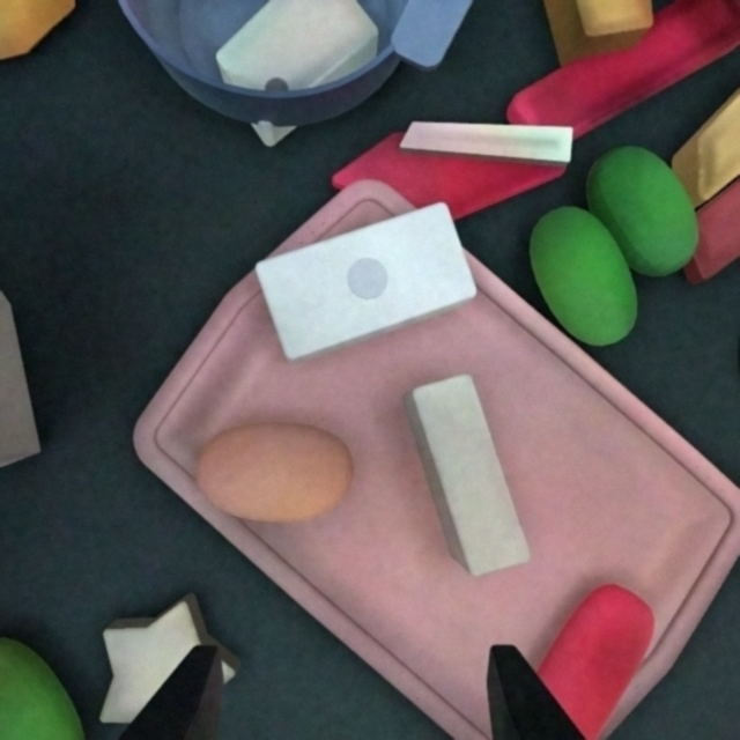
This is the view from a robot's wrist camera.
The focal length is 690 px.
Side of the green ellipsoid at (581,275) with respect to the end effector: left or right?
[A] left
[B] right
B
Should the end effector go left or right so it's aligned with the peach egg at (230,474)?
[A] right
[B] left
B
Does the spot at pixel (260,385) lie left or right of the jaws?
[A] right
[B] left
B
By how much should the gripper move forward to bring its tips level with the peach egg at (230,474)?
[A] 8.4 centimetres
[B] 12.1 centimetres
B
